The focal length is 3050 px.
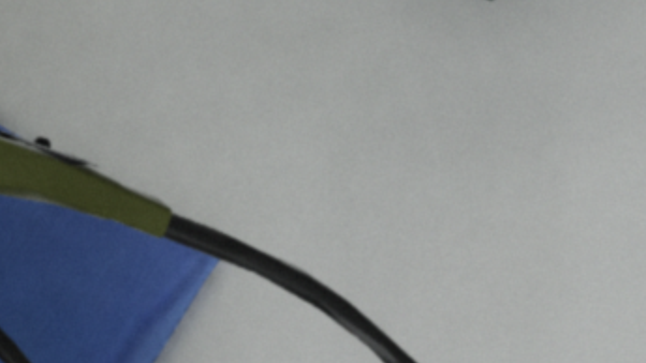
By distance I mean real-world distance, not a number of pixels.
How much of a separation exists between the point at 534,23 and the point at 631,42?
0.151 feet

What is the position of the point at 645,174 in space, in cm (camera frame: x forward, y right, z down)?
(122.4, 12.9, -0.3)

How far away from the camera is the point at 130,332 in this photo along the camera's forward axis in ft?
4.231

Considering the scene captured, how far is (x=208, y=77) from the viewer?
1338 mm

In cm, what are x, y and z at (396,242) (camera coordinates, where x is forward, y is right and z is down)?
(125.9, 3.0, 2.5)

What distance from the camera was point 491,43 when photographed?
1283 millimetres

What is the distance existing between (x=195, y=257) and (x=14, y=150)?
21.27 inches

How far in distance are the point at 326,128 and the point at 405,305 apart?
0.098 metres

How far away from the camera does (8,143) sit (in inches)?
29.64

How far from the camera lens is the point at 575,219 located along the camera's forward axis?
4.030 feet

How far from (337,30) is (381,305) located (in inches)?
5.41

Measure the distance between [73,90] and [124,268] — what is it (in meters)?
0.102

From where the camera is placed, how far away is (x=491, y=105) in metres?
1.269

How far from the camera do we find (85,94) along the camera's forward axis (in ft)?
4.470

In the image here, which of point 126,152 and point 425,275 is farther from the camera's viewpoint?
point 126,152

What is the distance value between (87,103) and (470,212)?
20.4 centimetres

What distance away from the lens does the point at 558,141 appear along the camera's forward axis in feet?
4.095

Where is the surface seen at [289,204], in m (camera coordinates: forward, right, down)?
(1.290, -0.014, 0.010)

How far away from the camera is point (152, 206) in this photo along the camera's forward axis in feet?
2.559
